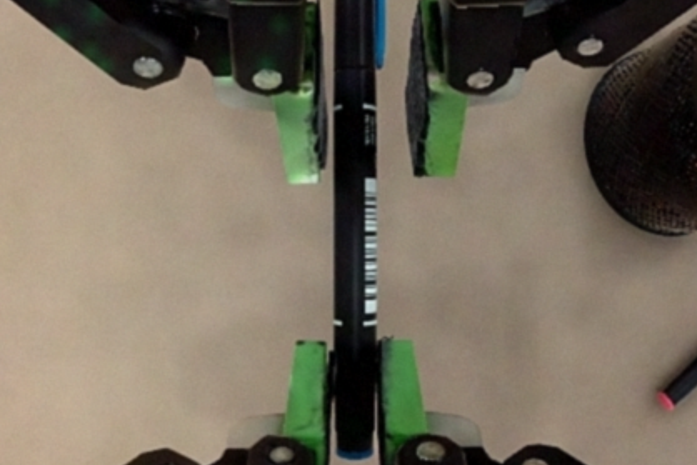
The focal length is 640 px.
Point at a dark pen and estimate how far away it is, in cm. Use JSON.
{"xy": [359, 304], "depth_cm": 14.7}
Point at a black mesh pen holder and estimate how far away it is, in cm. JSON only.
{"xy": [621, 130], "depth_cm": 22.0}
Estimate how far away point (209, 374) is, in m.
0.250
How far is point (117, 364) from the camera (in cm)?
25.0
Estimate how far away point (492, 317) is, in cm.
25.1
